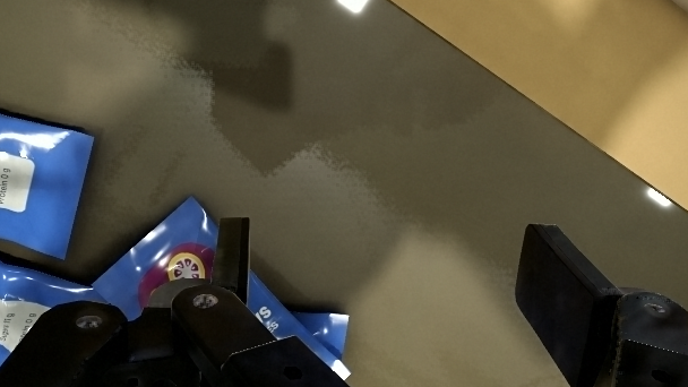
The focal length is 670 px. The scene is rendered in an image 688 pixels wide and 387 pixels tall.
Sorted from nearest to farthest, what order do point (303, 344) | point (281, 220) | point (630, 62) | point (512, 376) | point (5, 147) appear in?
point (303, 344)
point (5, 147)
point (281, 220)
point (512, 376)
point (630, 62)

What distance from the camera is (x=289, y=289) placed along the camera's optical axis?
26.1 cm

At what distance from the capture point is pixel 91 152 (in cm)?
23.7

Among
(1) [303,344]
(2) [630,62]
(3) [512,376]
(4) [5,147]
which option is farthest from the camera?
(2) [630,62]

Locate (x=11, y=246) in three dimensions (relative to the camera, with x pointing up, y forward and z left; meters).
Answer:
(-0.020, 0.245, 0.125)

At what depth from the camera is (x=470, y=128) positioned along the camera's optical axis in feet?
0.808

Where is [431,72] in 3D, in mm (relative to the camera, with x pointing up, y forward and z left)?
(43, 239, -31)

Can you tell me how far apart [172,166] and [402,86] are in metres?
0.088

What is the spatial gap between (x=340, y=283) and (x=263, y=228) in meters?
0.038

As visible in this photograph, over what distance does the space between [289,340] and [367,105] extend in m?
0.155

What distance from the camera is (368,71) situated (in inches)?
9.31

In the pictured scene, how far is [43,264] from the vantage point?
248 mm

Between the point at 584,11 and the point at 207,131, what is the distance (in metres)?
0.274

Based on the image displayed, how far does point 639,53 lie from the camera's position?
0.421m

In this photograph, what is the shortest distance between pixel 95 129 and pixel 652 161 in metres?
0.358

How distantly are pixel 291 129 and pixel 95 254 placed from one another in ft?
0.291

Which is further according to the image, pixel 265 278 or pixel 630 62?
pixel 630 62

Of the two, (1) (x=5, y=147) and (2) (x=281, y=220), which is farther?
(2) (x=281, y=220)

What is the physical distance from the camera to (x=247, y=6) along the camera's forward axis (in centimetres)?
22.6

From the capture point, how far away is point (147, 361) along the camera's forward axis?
0.107 metres

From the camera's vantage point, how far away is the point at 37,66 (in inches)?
8.88

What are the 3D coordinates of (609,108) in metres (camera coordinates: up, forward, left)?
(0.054, 0.431, -0.168)

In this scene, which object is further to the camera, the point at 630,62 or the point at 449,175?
the point at 630,62
